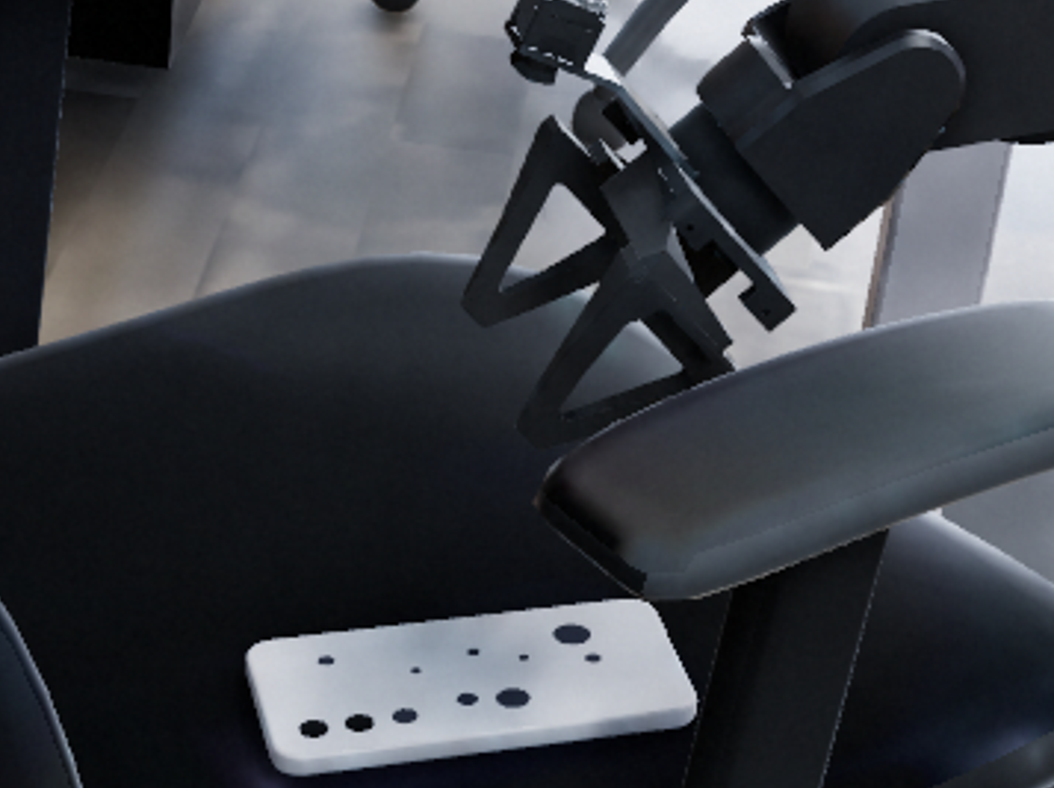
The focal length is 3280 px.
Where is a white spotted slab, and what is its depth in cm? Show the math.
Position in the image: (618, 647)
Opposite edges: (257, 711), (678, 658)
Span in pixels = sqrt((678 - 257)^2 + (711 - 658)^2) = 424 px
Physical span ≈ 16.3 cm
Distance = focal length * physical span / span in pixels = 3280 * 16.3 / 424 = 126.1 cm
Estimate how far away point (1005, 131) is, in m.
1.171
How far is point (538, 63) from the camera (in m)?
1.131
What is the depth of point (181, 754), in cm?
121.8
